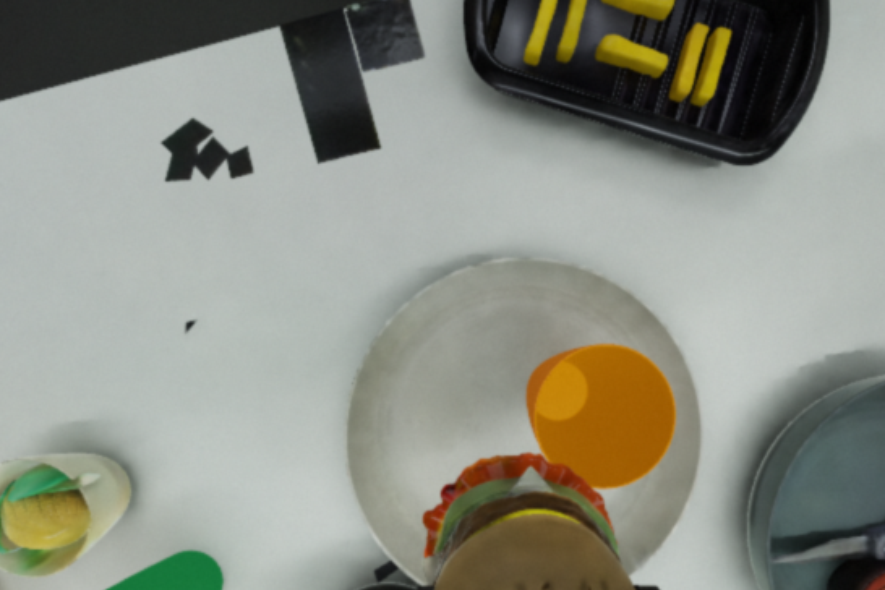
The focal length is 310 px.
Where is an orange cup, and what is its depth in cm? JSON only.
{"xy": [598, 428], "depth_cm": 21.8}
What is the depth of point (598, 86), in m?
0.241
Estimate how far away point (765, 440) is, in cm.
25.8
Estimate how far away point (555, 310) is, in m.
0.244
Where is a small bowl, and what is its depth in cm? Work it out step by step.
Position in the image: (26, 561)
Edge pixels: (42, 455), (57, 573)
Span in pixels = √((57 − 42)² + (573 − 455)²) = 119 px
Actual span ≈ 8.1 cm
Distance from the camera = focal length × actual span / span in pixels = 310 × 8.1 / 119 = 21.1 cm
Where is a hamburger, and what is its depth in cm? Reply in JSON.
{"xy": [547, 543], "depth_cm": 8.6}
